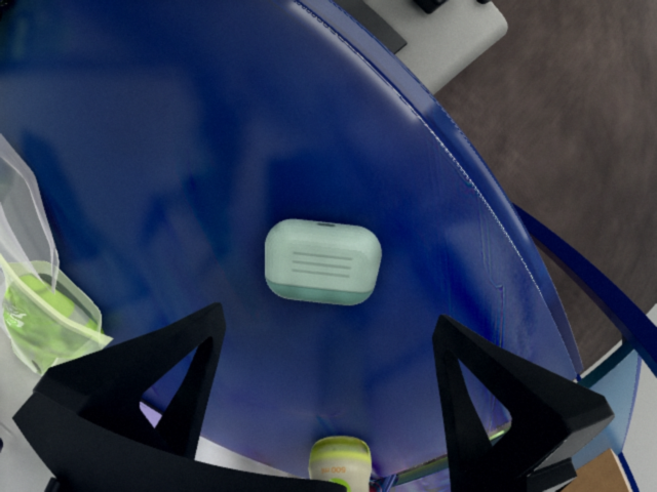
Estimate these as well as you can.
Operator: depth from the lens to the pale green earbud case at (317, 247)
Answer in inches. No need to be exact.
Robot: 5
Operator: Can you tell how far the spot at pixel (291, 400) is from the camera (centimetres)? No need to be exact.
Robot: 23
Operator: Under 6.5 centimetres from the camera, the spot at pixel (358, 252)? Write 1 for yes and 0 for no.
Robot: 0
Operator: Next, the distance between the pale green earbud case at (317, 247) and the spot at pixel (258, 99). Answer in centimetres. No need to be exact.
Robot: 8
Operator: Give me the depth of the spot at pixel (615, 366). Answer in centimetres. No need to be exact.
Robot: 24
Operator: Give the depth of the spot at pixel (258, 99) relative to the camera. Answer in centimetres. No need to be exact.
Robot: 13
